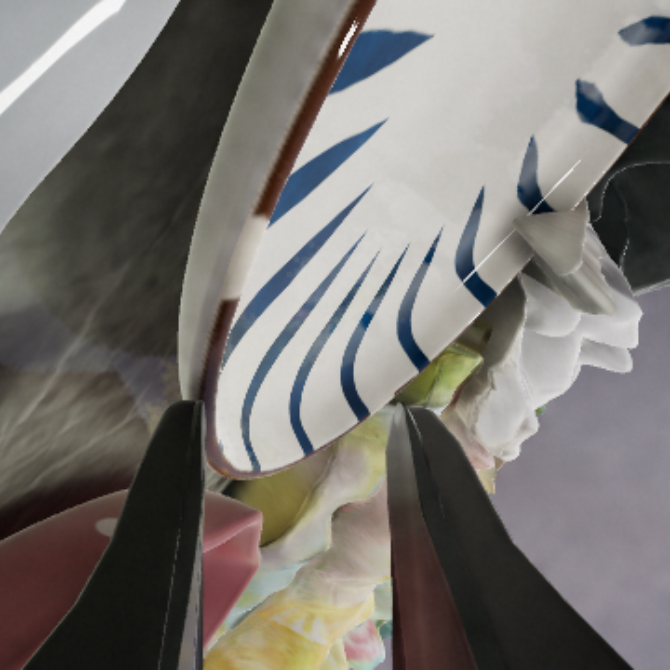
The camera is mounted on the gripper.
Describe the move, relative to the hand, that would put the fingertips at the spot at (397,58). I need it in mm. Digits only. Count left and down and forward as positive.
(-14, -52, 26)
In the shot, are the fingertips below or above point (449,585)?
above
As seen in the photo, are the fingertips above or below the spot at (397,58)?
below
